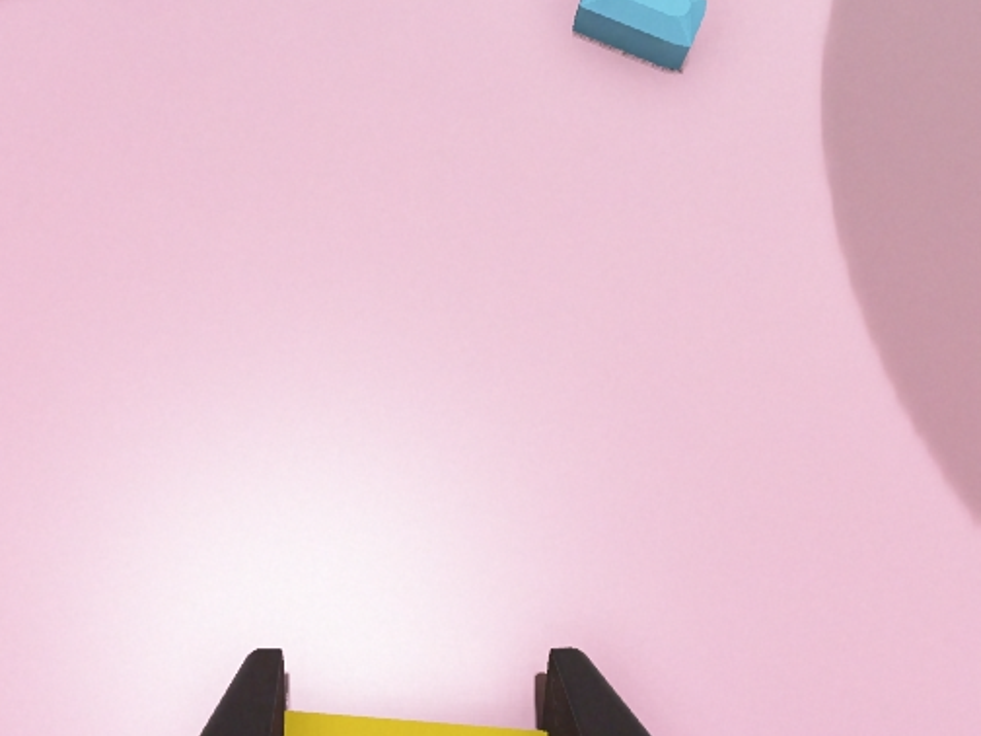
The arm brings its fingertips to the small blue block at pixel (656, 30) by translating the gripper 31 mm right, 49 mm up and 61 mm forward.
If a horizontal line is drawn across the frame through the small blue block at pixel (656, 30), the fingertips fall below it.
